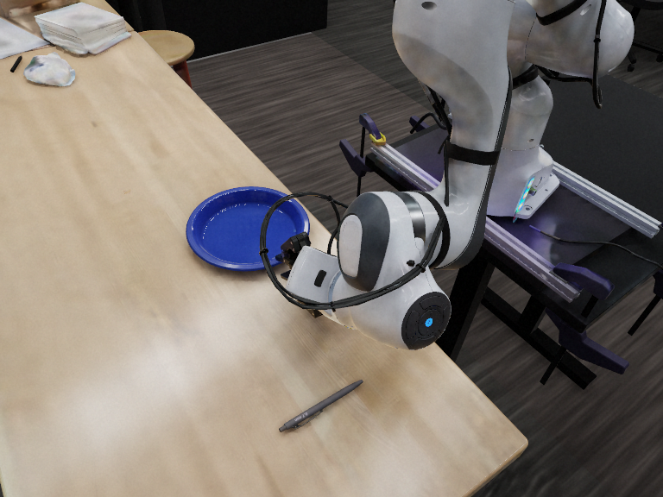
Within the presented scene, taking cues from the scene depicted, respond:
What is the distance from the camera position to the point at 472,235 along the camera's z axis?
23.48 inches

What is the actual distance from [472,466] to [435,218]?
33.5 centimetres

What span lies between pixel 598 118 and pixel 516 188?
562 mm

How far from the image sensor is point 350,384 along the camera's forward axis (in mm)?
719

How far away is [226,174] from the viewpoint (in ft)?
3.462

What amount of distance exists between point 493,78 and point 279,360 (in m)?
0.481

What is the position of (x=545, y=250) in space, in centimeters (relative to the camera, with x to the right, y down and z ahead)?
(39.8, 0.4, 94.1)

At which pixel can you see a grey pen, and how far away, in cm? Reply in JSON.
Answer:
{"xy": [298, 419], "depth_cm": 67.7}

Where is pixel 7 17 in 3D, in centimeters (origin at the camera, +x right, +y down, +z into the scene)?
(-98.2, -69.9, 153.0)

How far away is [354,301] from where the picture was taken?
48.2 cm

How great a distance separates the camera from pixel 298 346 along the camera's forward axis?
77.0 cm

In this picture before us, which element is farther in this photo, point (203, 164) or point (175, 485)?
point (203, 164)

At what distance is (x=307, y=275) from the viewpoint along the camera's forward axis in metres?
0.627

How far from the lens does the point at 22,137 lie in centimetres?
110.9

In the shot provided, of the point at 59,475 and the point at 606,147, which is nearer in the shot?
the point at 59,475

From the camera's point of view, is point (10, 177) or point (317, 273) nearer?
point (317, 273)

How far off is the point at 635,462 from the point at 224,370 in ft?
5.261

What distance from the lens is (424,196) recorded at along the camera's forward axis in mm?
586

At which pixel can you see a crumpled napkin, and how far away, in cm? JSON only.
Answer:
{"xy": [48, 64], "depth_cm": 127.5}
